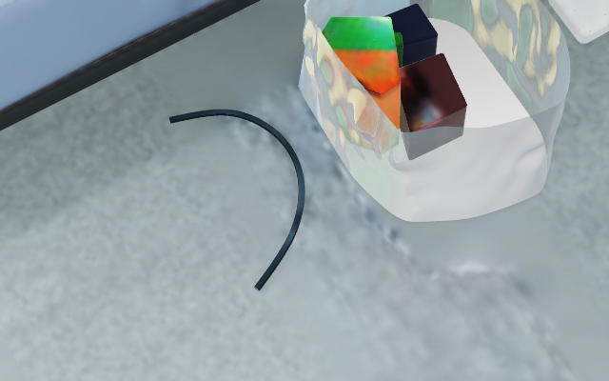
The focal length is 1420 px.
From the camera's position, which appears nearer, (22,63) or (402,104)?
(22,63)

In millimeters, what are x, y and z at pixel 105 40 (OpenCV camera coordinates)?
(-192, -144, 1363)

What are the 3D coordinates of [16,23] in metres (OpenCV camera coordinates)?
(-0.256, -0.149, 1.260)

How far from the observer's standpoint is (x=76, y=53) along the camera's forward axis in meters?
1.355

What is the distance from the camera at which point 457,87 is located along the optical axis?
4.612 ft

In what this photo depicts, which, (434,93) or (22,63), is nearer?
(22,63)

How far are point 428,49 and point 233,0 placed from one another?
0.210m

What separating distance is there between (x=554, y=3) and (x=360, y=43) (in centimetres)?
27.1

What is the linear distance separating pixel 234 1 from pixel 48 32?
20.8 centimetres

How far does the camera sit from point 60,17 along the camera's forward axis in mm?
1289

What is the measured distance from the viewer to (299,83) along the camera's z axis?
149.4 centimetres

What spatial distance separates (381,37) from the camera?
4.434 ft

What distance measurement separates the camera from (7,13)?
124.4cm

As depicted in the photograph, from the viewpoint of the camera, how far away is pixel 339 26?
4.457ft

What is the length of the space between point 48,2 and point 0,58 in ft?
0.250

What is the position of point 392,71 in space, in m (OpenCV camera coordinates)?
(0.083, -0.112, 1.337)

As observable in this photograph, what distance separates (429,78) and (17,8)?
1.360ft

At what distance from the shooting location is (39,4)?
4.117ft

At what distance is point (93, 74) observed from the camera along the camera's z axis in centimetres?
139.9

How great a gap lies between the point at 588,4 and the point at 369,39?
0.279 metres

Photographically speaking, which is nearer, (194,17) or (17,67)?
(17,67)
